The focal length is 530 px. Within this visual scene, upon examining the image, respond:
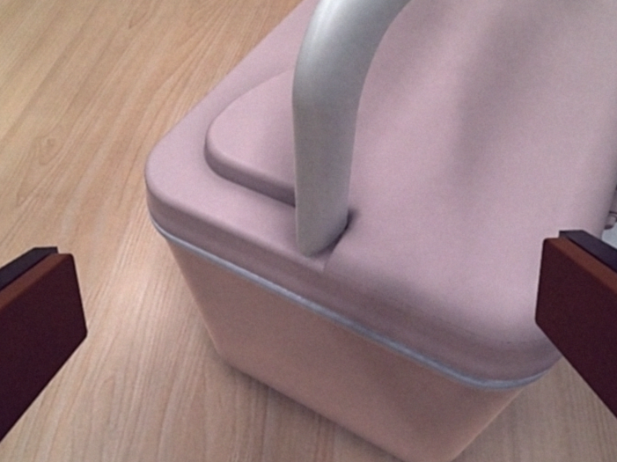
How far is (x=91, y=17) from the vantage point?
1.669ft

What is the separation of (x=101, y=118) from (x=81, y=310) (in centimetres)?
37.3

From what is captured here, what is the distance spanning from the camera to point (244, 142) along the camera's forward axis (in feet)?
0.594

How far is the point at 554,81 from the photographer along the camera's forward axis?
0.633 ft

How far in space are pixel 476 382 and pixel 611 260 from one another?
3.71 inches

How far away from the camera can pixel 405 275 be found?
5.85 inches

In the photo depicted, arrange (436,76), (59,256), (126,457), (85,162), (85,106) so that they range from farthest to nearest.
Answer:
1. (85,106)
2. (85,162)
3. (126,457)
4. (436,76)
5. (59,256)

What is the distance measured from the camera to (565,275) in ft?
0.247

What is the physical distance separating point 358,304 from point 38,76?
0.417 meters

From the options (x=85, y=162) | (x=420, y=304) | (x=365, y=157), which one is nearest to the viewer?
(x=420, y=304)

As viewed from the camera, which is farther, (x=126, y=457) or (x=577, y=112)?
(x=126, y=457)

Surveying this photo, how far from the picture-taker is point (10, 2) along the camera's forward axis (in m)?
0.528

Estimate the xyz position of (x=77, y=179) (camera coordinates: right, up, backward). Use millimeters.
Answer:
(-168, 37, -381)

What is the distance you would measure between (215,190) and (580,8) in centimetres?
17.3

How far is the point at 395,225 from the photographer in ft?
0.514

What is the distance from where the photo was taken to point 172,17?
0.505 meters

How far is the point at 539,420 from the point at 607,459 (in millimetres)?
34

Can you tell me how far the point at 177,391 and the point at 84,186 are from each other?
6.88 inches

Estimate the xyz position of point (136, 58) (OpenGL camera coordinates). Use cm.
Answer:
(-15.2, 15.3, -46.7)

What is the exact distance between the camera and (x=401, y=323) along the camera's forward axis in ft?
0.508

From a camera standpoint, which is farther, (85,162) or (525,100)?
(85,162)

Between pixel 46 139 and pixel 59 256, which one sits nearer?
pixel 59 256

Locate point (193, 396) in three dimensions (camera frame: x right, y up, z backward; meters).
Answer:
(-0.062, -0.090, -0.284)
